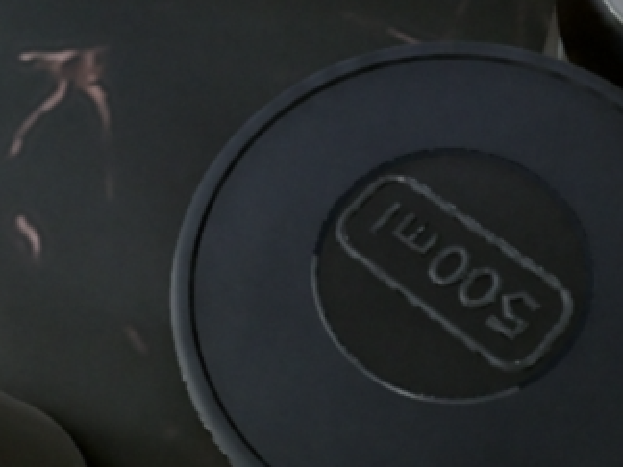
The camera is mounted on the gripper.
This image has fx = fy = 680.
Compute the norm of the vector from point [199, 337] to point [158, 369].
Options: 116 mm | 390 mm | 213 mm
116 mm
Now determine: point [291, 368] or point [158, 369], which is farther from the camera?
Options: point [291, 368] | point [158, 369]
point [158, 369]
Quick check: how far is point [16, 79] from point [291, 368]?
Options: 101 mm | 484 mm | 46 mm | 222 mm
222 mm
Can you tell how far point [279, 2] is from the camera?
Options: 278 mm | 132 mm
278 mm
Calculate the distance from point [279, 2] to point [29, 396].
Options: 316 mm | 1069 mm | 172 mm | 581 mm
172 mm
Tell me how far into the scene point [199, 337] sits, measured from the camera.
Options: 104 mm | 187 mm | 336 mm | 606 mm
104 mm
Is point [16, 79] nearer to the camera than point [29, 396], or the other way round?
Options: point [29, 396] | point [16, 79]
point [29, 396]
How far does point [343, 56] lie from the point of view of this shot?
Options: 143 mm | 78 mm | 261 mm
261 mm
